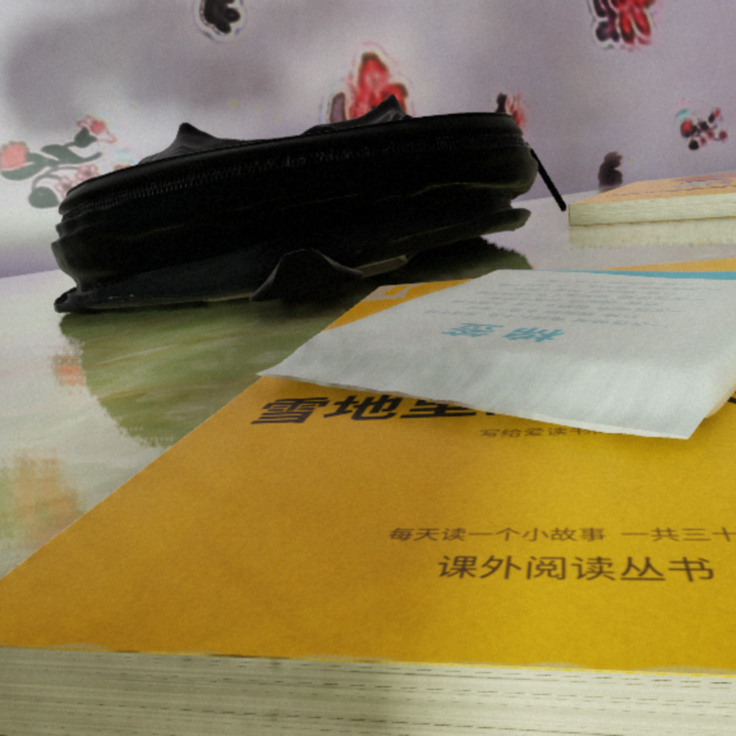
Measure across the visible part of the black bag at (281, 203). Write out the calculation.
True span ≈ 24.5 cm
Opposite edges: (58, 235), (542, 167)
Span in pixels = √((542 − 58)² + (235 − 167)²) = 489 px
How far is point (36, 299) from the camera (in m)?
0.46
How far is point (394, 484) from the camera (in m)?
0.10
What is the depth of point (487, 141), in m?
0.34
